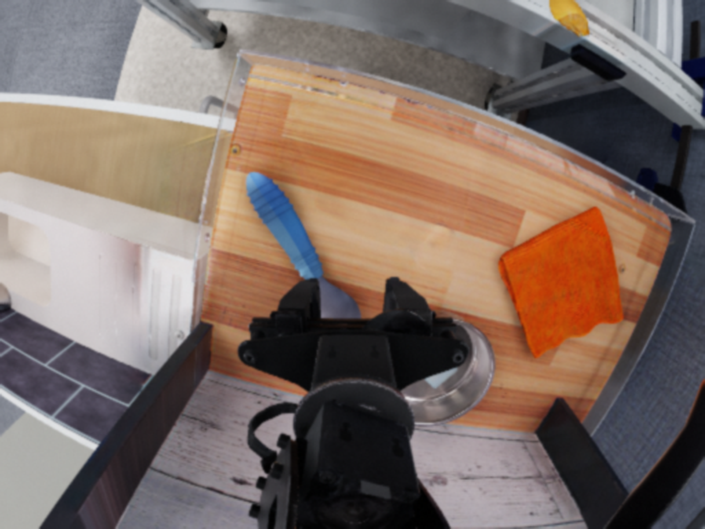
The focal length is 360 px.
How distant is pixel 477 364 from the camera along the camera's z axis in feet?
0.93

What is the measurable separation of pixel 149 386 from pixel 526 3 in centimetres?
37.6

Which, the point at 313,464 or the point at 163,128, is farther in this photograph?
the point at 163,128

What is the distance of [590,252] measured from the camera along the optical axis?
0.25 m

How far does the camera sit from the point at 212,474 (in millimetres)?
187

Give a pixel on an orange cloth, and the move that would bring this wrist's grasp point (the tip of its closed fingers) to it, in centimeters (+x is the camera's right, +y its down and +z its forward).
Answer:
(551, 283), offset (16.0, -0.5, 4.6)

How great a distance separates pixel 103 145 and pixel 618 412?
0.63m

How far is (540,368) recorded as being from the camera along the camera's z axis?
290 millimetres

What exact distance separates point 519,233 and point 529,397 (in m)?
0.16

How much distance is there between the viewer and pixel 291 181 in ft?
0.80

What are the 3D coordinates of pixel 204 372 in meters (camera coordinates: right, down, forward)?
(-0.126, 0.092, 0.278)

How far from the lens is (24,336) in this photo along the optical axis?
9.08 inches

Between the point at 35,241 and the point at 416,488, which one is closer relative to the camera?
the point at 416,488

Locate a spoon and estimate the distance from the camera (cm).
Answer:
[309,262], 25.0 cm

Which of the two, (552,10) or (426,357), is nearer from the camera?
(426,357)

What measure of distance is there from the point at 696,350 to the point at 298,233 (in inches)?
14.54

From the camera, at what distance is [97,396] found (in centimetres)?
21.7

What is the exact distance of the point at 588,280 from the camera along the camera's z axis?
0.26 metres

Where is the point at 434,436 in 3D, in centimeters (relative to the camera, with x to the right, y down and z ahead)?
(7.2, 15.0, 28.4)
